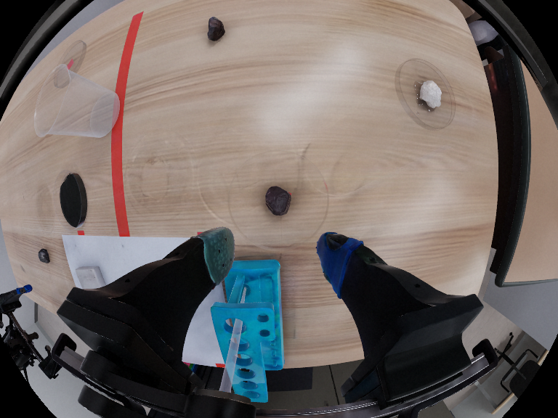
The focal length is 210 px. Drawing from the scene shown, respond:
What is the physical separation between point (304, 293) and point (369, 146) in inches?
6.87

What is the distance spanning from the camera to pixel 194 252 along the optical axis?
0.272 feet

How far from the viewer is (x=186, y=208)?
8.17 inches

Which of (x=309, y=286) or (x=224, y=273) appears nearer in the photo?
(x=224, y=273)

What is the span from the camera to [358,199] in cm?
20.5

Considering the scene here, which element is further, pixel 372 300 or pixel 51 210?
pixel 51 210

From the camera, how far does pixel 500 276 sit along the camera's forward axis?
214mm

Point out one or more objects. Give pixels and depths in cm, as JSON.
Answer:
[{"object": "brown mineral", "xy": [274, 204], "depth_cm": 18.4}, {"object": "dark mineral", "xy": [219, 32], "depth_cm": 16.5}, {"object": "clear plastic beaker", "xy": [77, 107], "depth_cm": 12.0}, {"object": "clear petri dish", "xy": [301, 175], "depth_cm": 20.0}]

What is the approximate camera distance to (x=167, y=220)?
0.210m

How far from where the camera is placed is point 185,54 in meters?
0.179

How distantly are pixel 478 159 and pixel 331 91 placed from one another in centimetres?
23.1

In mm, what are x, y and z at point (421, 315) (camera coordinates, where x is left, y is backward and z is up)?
(-32, -36, -24)

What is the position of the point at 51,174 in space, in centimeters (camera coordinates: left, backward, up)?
(37.8, -19.9, 5.7)

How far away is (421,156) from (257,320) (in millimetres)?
236

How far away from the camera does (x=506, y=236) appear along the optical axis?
0.741 feet

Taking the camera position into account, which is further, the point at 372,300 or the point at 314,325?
the point at 314,325

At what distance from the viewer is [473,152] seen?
0.635 ft

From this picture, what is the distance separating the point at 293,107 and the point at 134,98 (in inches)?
7.46
